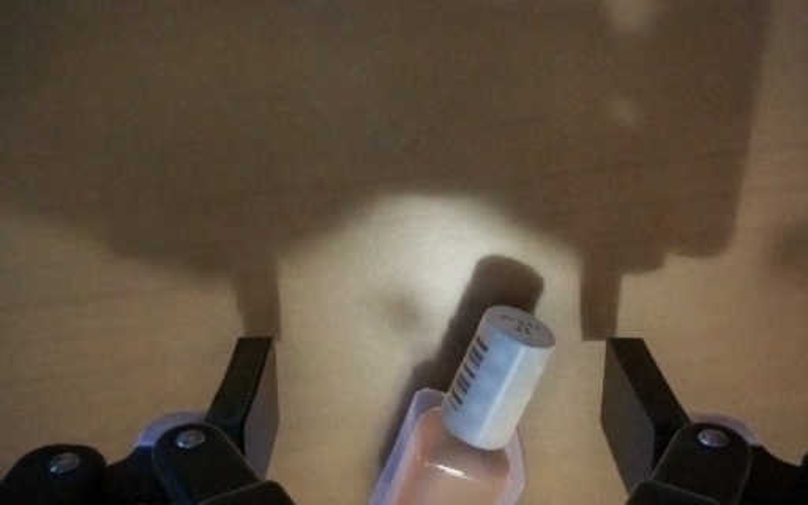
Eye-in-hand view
1. What planar nudge makes the fingers point straight at point 549,144? Say it as you would aloud.
right by two centimetres; up by five centimetres
2. How far forward until the jaws are level with point 87,144? Say it as you would aloud.
one centimetre
3. Needed: the hand-frame displacement taking the fingertips to point 95,52. Say it as you would aloud.
left by seven centimetres; up by seven centimetres; forward by one centimetre
